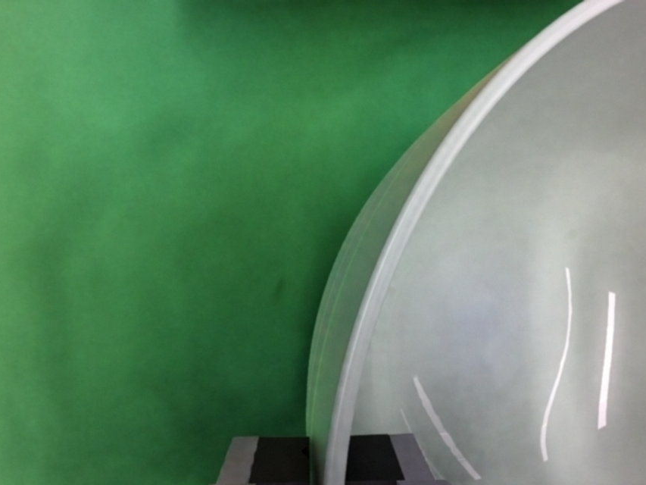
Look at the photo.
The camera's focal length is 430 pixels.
What distance separates the point at (29,136) from the point at (147,148)? In centimetres, please. Answer in JSON. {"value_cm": 4.6}
Measure the straight-line distance from the point at (245,280) to the point at (167,211). In centimetres, please. Answer in JSON. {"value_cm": 4.8}
distance from camera to the point at (29,136)? In centimetres, please. Answer in JSON. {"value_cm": 18.0}
The point at (587,229) closer than 8.2 cm to the lens? Answer in JSON. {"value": false}
Tell me how far it is between the point at (587,229) and the point at (0,42). In centimetres, please. Answer in JSON. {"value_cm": 25.6}
So how far away from us is the point at (147,148) in this picture? In centimetres, please. Answer in JSON. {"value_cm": 19.2}
Tell me how far into the scene the point at (238,380) sits, measured from the camera. In centimetres, please. Answer in JSON. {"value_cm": 21.0}
Could you estimate how far the point at (245,280) is from the camera? In centimetres, please. Answer in JSON. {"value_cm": 20.8}
